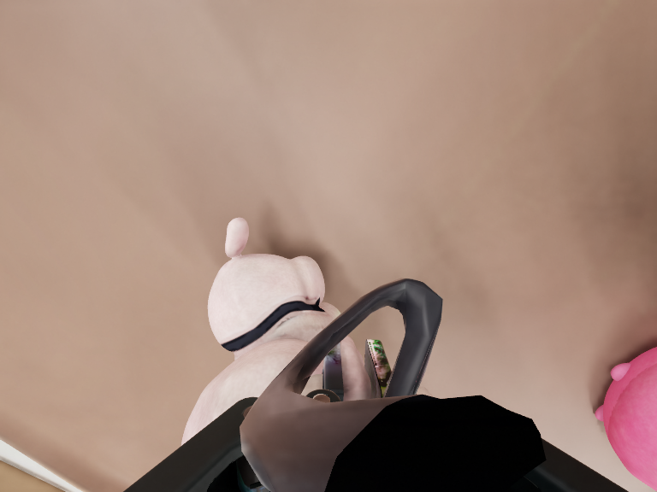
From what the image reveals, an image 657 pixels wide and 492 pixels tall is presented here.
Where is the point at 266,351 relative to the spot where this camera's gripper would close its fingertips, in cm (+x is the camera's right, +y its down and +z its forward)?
(-4.2, 0.7, 2.5)

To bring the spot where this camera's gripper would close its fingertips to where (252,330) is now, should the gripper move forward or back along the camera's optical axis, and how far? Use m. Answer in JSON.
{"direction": "forward", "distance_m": 0.057}

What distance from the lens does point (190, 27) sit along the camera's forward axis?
8.11 inches

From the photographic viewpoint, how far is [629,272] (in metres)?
0.302

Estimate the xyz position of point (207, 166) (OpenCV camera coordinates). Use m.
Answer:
(-0.099, -0.066, 0.247)

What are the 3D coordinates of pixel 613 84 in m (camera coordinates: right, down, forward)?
(0.216, -0.122, 0.228)

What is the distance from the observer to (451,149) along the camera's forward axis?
245 millimetres

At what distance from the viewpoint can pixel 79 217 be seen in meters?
0.263

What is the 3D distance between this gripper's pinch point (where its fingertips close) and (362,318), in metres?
0.068

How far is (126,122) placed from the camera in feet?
0.757

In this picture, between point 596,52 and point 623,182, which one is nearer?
point 596,52

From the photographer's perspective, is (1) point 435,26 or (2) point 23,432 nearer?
(1) point 435,26

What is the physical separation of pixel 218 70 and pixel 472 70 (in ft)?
0.609

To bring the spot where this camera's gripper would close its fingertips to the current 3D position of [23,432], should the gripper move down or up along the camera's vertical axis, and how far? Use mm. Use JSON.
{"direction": "down", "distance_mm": 184}

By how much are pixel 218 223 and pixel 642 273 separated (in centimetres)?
41.9

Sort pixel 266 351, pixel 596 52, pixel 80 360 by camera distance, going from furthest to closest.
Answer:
pixel 80 360
pixel 596 52
pixel 266 351

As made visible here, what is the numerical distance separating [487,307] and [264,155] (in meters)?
0.269

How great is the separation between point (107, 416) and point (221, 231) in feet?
1.013

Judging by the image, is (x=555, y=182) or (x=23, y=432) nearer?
(x=555, y=182)

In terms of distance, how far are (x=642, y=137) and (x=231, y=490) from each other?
0.362 metres

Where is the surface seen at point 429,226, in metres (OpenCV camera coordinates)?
(0.092, -0.018, 0.275)

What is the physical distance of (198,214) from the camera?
26.5cm

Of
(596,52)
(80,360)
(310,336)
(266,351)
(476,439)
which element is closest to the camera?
(476,439)

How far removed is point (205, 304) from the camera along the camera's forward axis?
1.006 ft

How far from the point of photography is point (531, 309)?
319 mm

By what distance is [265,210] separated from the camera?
10.41 inches

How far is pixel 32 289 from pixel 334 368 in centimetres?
34.6
